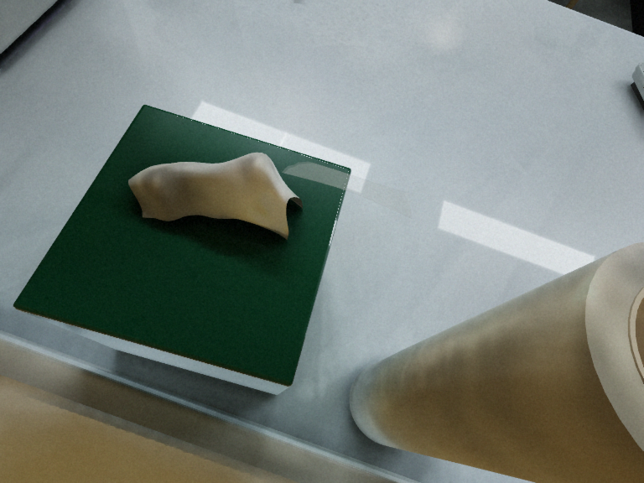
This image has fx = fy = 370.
I'm checking: the surface at (x=240, y=304) further than 30 centimetres from the camera?
(1) No
(2) Yes
(1) No
I'm checking: the green tissue box at pixel (x=170, y=314) further than 6 centimetres from the camera?
(1) No
(2) Yes
(2) Yes
I'm checking: the surface at (x=240, y=118) further than 70 centimetres from the camera?
(1) No
(2) Yes
(1) No
I'm checking: the surface at (x=610, y=94) further than 20 centimetres from the camera?
(1) No
(2) Yes
(2) Yes
